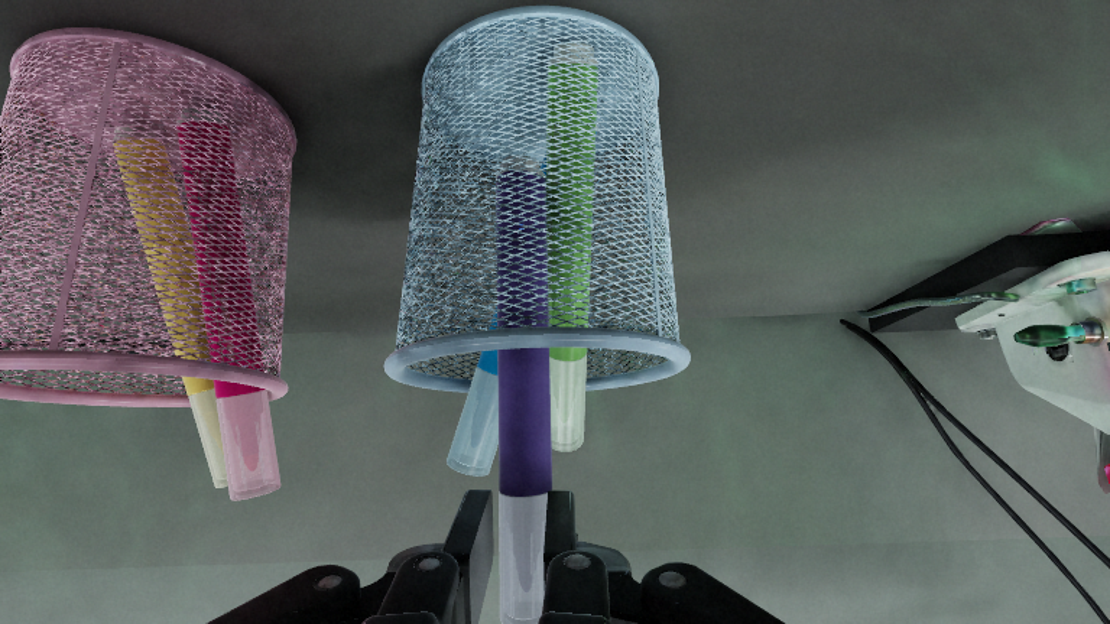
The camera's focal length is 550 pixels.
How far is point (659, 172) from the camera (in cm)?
16.7
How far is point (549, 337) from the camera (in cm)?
12.5
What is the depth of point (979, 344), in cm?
51.7
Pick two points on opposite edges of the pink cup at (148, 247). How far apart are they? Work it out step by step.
Physical size ≈ 12.9 cm
Edge pixels: (148, 36), (148, 406)
Size in pixels = 406 - 36 = 370 px
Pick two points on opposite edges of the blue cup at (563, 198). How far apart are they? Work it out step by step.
Physical size ≈ 7.3 cm
Edge pixels: (412, 200), (666, 197)
Size in pixels = sqrt((666 - 412)^2 + (200 - 197)^2) = 254 px
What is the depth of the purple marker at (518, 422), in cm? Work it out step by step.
Physical size ≈ 1.5 cm
Edge pixels: (498, 422), (550, 422)
Size in pixels = 550 - 498 = 52 px
Distance = focal length * physical size / size in pixels = 550 * 1.5 / 52 = 15.9 cm
